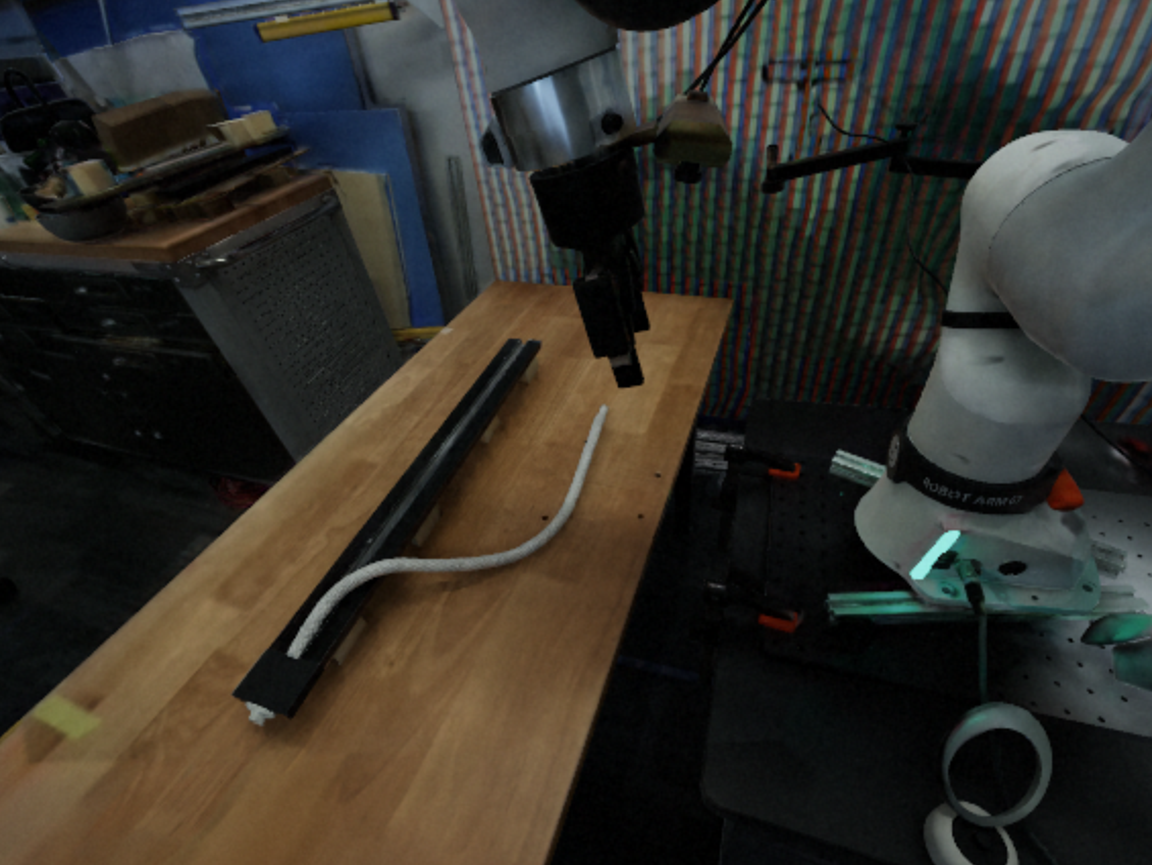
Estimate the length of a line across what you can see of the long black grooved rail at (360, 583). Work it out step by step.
Real size ≈ 64.8 cm
Endpoints: (252, 722), (536, 359)
Size in pixels = √((536 - 252)² + (722 - 359)²) = 461 px
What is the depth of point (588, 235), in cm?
35.3
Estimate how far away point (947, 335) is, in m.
0.442
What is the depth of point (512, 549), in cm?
65.3
